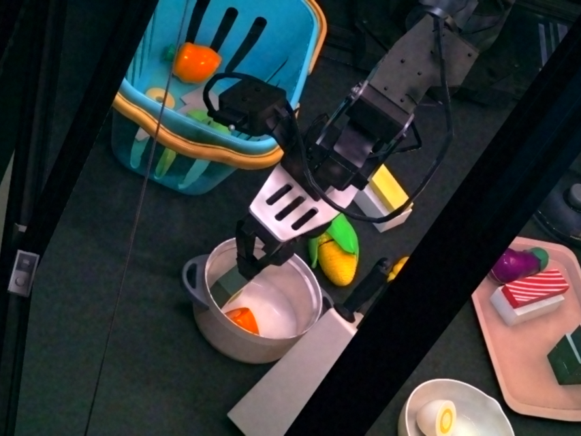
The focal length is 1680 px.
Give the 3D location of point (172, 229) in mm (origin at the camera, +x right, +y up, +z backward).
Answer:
(-114, -12, -1627)

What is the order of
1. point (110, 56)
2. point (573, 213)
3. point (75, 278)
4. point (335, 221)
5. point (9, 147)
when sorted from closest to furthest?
point (110, 56), point (75, 278), point (335, 221), point (573, 213), point (9, 147)

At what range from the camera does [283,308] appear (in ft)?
5.280

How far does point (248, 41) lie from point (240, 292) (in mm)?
373

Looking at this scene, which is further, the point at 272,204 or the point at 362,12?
the point at 362,12

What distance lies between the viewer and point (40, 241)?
1.476 m

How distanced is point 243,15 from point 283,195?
365 mm

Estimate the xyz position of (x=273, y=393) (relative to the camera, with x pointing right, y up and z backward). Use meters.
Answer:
(-0.015, -0.154, -1.471)

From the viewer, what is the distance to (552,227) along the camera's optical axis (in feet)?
5.986

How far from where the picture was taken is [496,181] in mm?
561

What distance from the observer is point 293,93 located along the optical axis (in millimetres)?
1620

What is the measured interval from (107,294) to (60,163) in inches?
7.67

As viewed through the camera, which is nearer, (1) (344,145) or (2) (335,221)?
(1) (344,145)

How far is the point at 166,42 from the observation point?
1.756m

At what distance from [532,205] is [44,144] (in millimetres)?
1087

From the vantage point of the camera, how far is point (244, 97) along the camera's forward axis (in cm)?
143.7

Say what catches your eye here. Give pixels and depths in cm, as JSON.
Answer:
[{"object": "striped toy slab", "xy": [532, 287], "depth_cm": 171.4}]

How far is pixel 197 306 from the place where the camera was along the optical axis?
1545 mm
